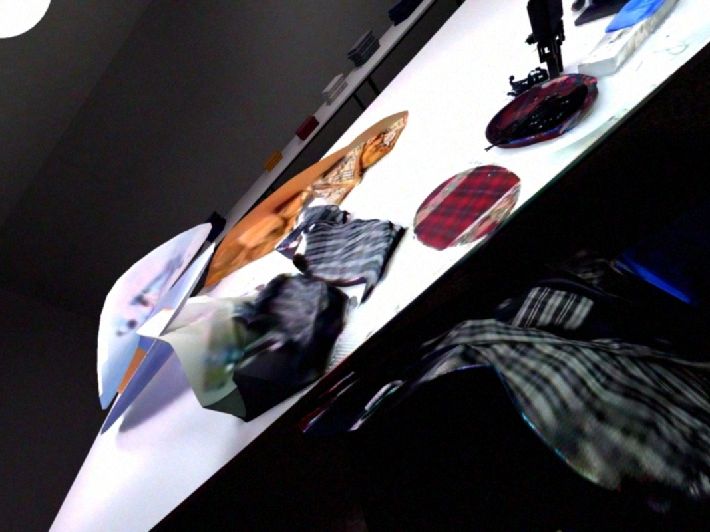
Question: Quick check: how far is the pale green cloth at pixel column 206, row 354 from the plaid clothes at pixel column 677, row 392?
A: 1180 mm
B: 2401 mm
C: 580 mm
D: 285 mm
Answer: A

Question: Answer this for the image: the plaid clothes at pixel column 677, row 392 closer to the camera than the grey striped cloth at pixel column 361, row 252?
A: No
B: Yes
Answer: B

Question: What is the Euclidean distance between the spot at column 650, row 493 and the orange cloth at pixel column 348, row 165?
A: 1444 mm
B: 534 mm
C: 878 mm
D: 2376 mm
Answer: A

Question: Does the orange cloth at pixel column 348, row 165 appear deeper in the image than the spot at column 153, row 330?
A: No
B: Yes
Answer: B

